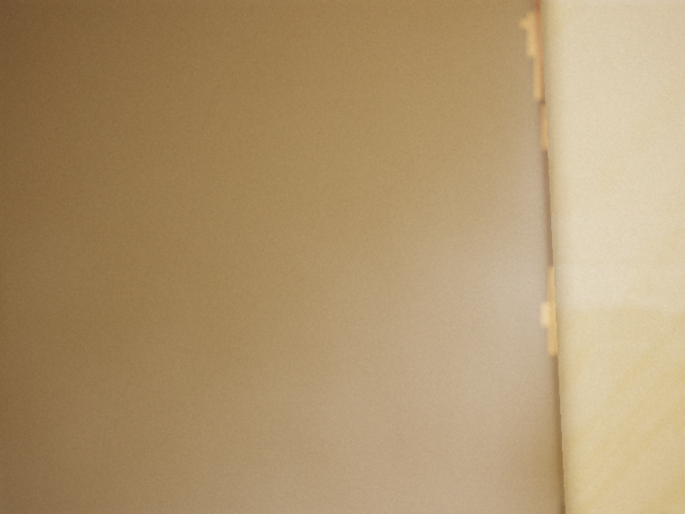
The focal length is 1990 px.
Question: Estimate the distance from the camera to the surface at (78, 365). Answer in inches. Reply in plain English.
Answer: In this image, the depth of the surface at (78, 365) is roughly 11.8 inches.

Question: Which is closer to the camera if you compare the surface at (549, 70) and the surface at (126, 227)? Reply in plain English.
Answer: Checking the surface at (549, 70) against the surface at (126, 227), the one with less depth is the surface at (126, 227).

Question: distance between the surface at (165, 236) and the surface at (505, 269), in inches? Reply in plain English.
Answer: Taking depth into account, the surface at (165, 236) and the surface at (505, 269) are 8.1 inches apart.

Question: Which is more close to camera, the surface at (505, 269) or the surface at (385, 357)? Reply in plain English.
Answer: Checking the surface at (505, 269) against the surface at (385, 357), the one with less depth is the surface at (385, 357).

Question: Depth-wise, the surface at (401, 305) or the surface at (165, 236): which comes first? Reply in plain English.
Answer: Comparing the surface at (401, 305) and the surface at (165, 236), the smaller distance from the camera belongs to the surface at (165, 236).

